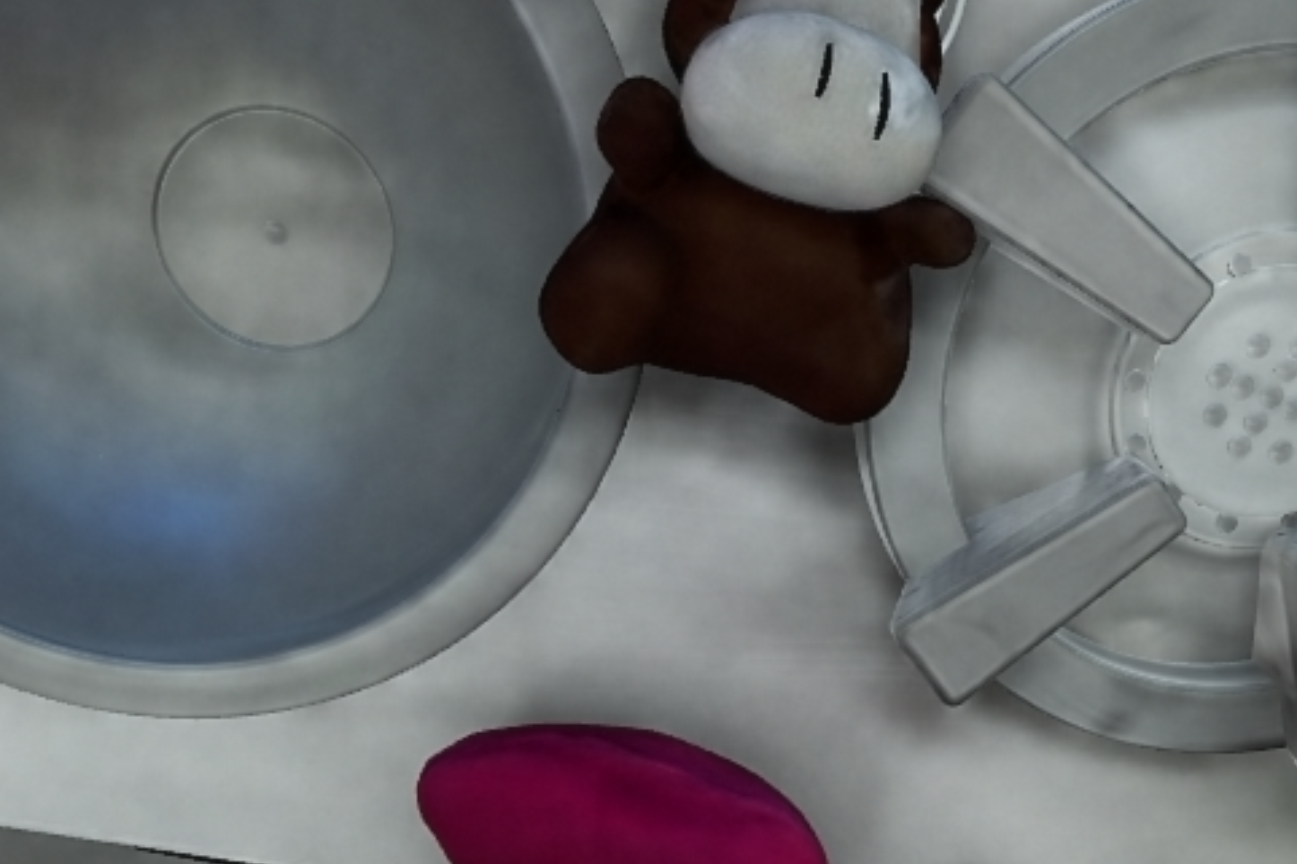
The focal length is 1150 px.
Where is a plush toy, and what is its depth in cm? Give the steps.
Position in the image: (709, 192)
Endpoints: (601, 104), (933, 175)
Size in the image = √((933 − 601)² + (175 − 104)²) = 340 px
True size ≈ 4.5 cm
Depth = focal length × true size / size in the image = 1150 × 4.5 / 340 = 15.2 cm
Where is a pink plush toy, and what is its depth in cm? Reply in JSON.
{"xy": [647, 824], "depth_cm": 17.7}
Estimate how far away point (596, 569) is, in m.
0.20
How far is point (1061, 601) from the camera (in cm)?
18.0
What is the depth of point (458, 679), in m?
0.21
